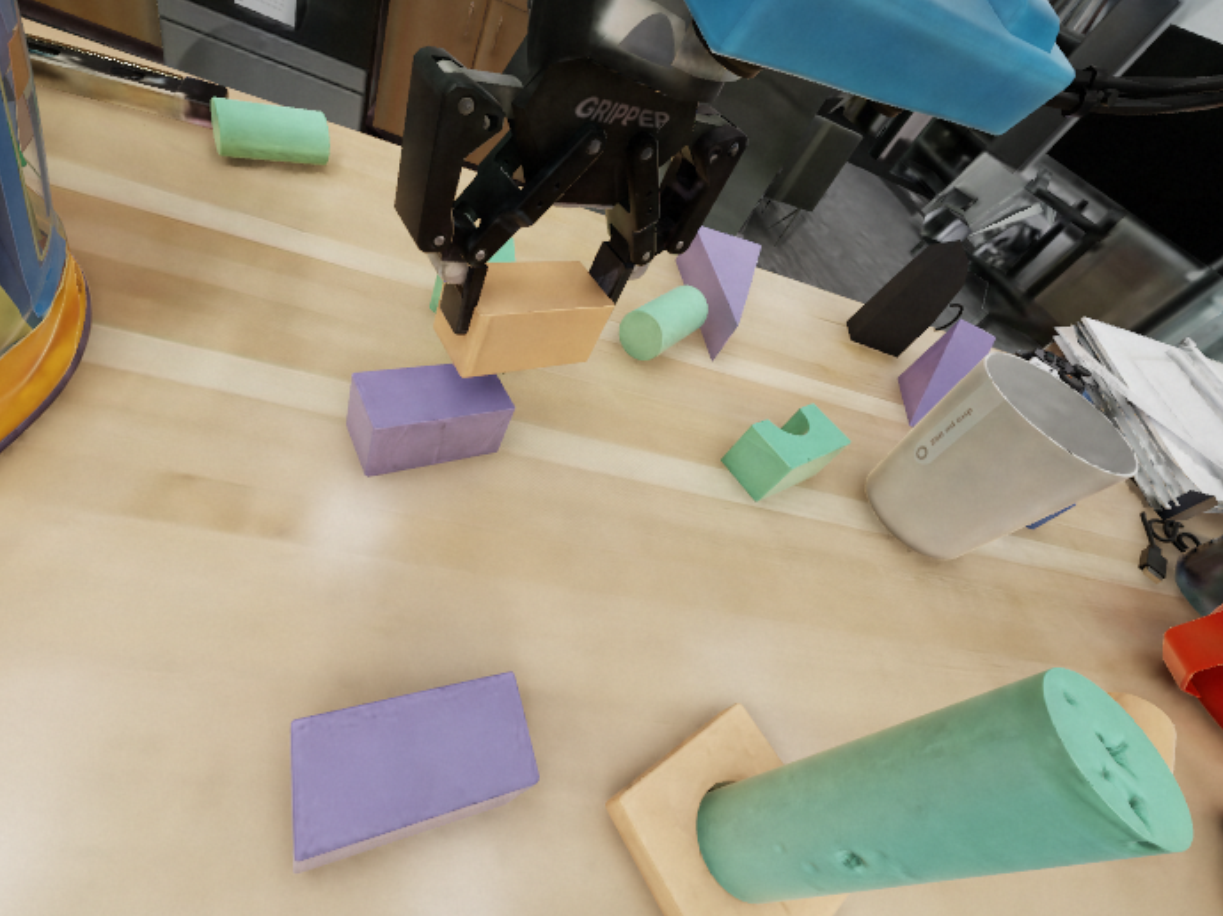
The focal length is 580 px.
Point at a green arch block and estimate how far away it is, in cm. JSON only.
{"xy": [801, 453], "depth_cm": 36.5}
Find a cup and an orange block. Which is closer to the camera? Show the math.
Cup: at (1064, 444), depth ≈ 37.7 cm
Orange block: at (519, 309), depth ≈ 25.5 cm
Comparison: 25.5 < 37.7
Closer to the camera: orange block
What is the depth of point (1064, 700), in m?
0.14
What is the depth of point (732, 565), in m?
0.34
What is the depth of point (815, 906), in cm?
21.7
